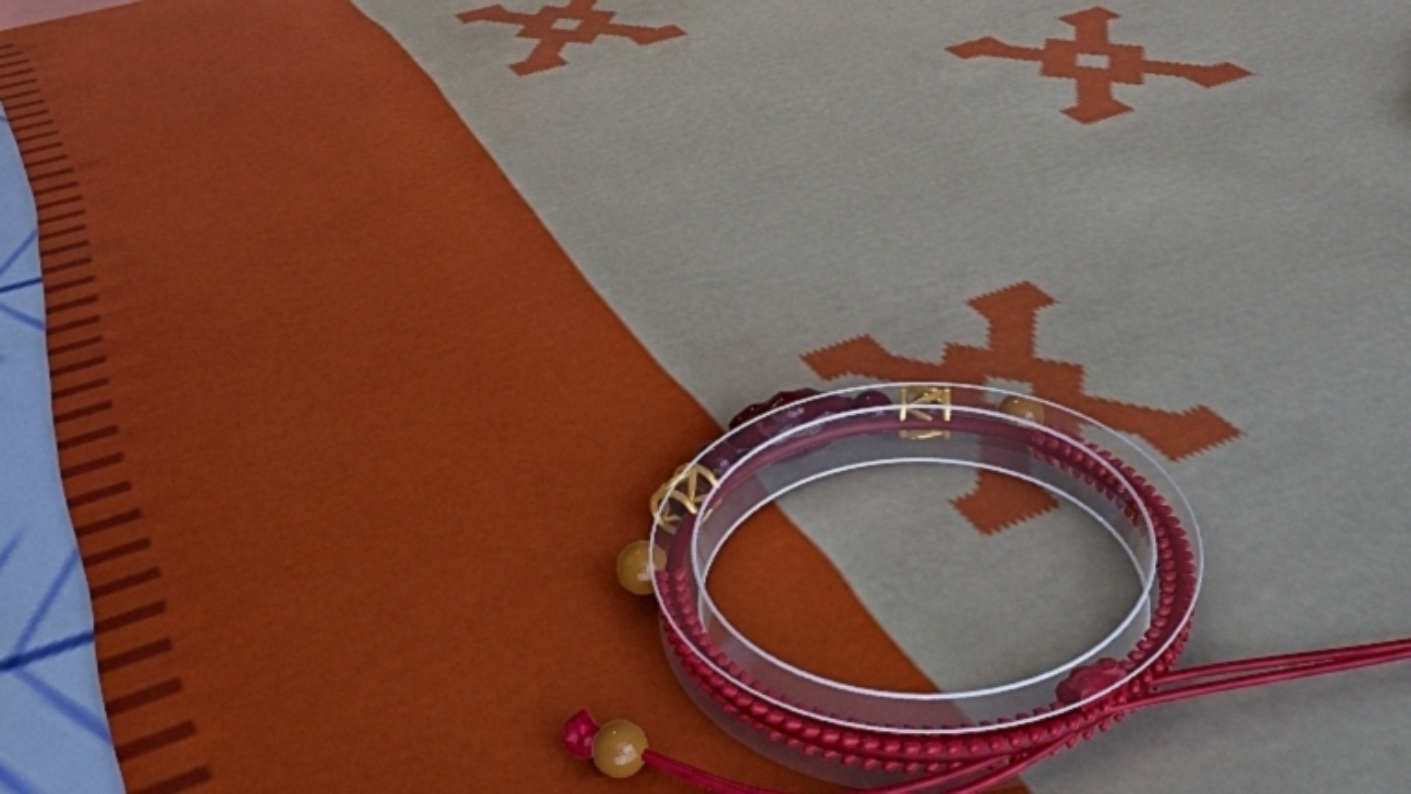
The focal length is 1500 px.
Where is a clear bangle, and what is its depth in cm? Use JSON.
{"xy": [869, 431], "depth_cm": 19.0}
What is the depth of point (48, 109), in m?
0.326
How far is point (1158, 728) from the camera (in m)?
0.152
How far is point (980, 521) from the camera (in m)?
0.182
